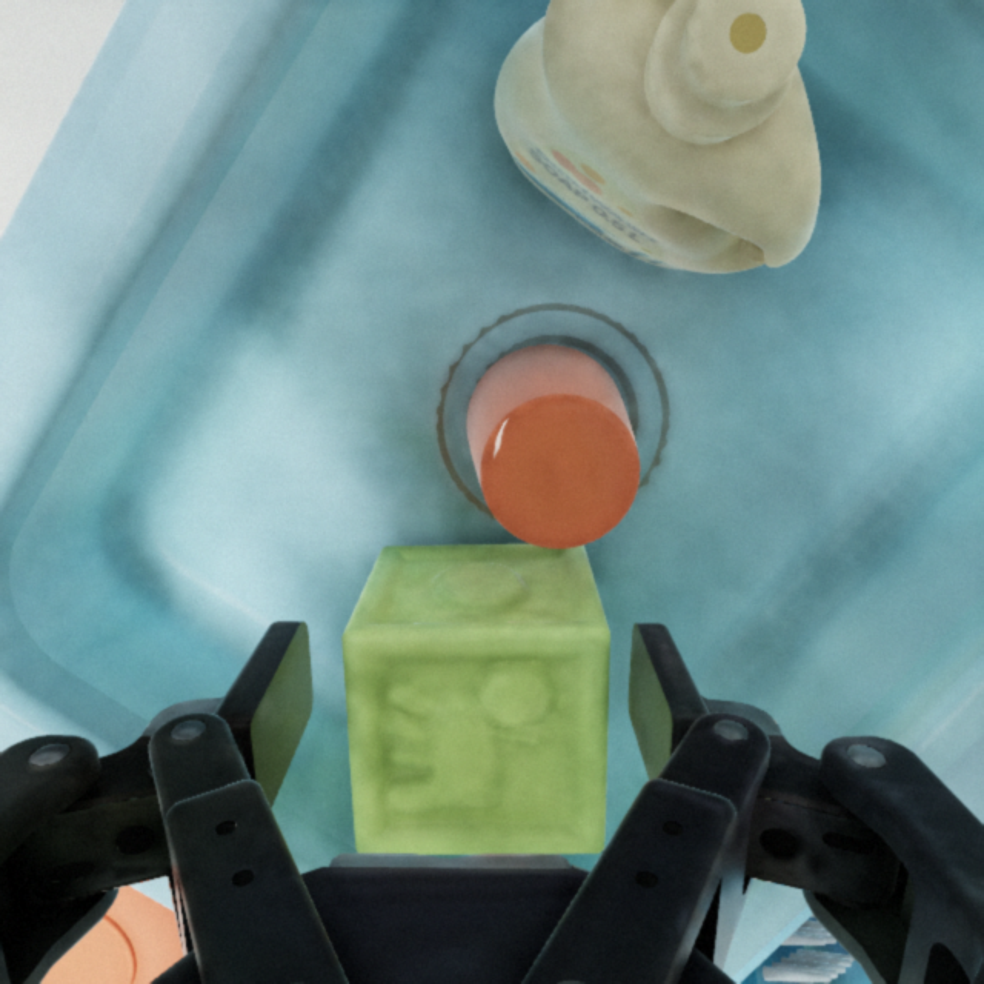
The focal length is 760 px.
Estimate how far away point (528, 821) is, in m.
0.166
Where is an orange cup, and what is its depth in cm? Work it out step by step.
Pixel: (551, 480)
Endpoints: (476, 471), (628, 421)
Apparent size = √((628 − 476)² + (471 − 421)²) = 160 px
True size ≈ 3.0 cm
Depth = focal length × true size / apparent size = 760 × 3.0 / 160 = 14.2 cm
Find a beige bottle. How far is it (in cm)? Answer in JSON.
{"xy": [644, 148], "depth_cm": 10.8}
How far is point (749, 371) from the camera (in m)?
0.191
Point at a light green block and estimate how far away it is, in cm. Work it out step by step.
Pixel: (446, 637)
Endpoints: (346, 699), (608, 699)
Apparent size = 608 − 346 = 262 px
True size ≈ 5.4 cm
Depth = focal length × true size / apparent size = 760 × 5.4 / 262 = 15.7 cm
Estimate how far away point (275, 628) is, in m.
0.154
